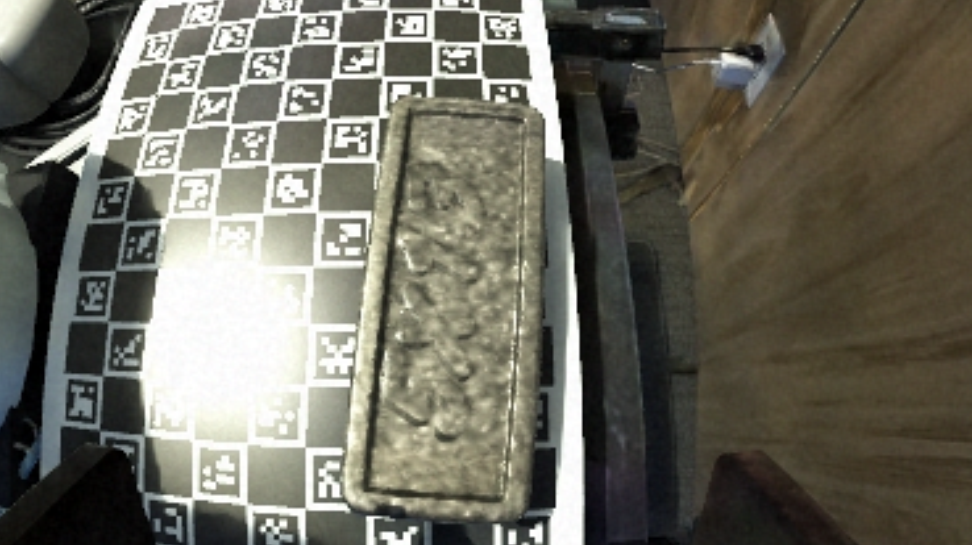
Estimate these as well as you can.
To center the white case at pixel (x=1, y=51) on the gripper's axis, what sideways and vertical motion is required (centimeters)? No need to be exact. 29 cm to the left, 15 cm up
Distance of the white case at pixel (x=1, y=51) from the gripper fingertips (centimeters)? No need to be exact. approximately 38 cm
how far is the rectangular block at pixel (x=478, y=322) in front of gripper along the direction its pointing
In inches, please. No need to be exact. approximately 3 in
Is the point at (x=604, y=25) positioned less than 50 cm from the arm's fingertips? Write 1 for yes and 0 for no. 1
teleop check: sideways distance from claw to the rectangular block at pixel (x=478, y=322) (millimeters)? 14 mm to the right
